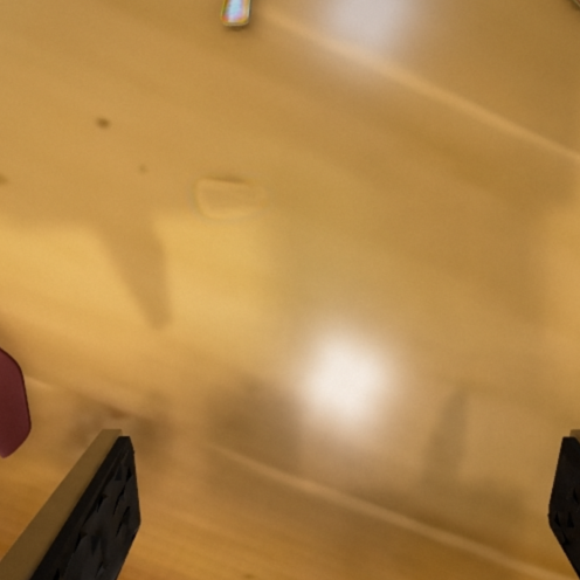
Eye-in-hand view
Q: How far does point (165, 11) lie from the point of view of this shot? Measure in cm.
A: I'd say 13.3 centimetres.
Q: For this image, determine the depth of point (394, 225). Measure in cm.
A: Somewhere near 14.6 centimetres.
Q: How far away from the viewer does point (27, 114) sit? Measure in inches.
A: Looks like 5.5 inches.
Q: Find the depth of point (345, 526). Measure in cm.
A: Close to 17.3 centimetres.
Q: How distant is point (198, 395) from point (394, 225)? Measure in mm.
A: Approximately 82 millimetres.
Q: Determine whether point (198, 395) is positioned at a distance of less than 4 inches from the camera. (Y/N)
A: N
